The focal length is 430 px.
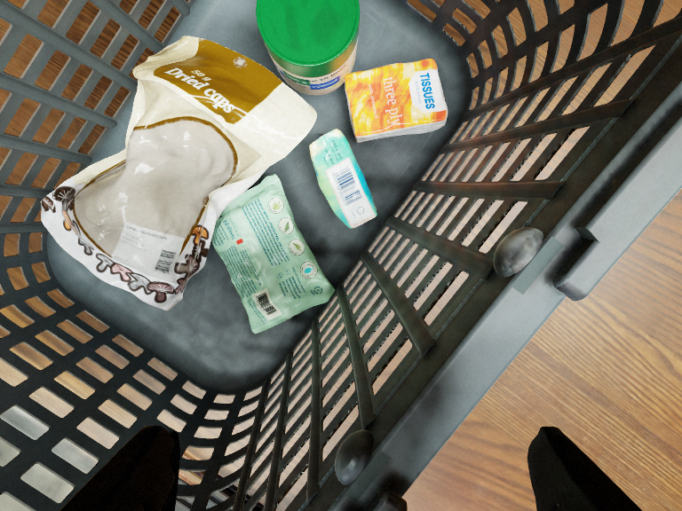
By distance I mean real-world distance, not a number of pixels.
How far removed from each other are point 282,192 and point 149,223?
106 millimetres

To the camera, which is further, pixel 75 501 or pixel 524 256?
pixel 524 256

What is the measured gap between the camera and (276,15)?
27.9cm

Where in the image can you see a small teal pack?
[327, 152]

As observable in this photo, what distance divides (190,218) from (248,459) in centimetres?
17.9

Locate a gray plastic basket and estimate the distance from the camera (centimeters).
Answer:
[618, 145], 13.7 centimeters

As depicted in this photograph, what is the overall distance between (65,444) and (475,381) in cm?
45.7

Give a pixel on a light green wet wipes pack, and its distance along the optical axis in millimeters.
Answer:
(272,271), 365 millimeters

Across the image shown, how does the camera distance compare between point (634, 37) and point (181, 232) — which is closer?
point (634, 37)

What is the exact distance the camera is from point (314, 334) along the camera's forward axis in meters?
0.338

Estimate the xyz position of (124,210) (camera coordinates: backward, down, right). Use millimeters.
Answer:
(-303, -31, -151)

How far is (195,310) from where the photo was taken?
15.31 inches

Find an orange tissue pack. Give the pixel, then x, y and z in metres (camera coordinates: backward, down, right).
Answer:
(381, 102), at (-0.338, -0.119, 0.031)

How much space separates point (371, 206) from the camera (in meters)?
0.327

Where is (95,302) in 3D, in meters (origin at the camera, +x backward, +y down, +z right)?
(-0.381, 0.042, -0.216)

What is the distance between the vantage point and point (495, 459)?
436 mm

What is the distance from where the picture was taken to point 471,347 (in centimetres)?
14.1

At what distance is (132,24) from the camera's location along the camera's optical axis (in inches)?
11.89

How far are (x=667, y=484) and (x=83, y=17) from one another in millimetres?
716

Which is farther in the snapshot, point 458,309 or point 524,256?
point 458,309

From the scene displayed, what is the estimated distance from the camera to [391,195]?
37.5cm
